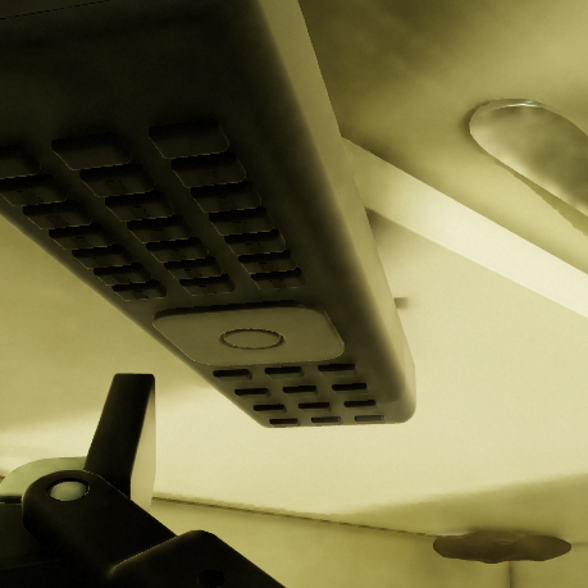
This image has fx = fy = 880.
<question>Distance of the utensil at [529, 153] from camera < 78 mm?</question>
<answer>No</answer>
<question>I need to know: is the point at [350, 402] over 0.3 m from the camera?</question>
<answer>No</answer>
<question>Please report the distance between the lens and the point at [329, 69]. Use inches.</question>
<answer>6.1 in</answer>
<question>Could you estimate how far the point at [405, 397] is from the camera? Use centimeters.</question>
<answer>23.8 cm</answer>
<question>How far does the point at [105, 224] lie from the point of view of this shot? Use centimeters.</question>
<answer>12.8 cm</answer>
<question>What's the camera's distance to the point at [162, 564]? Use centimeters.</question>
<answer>9.1 cm</answer>
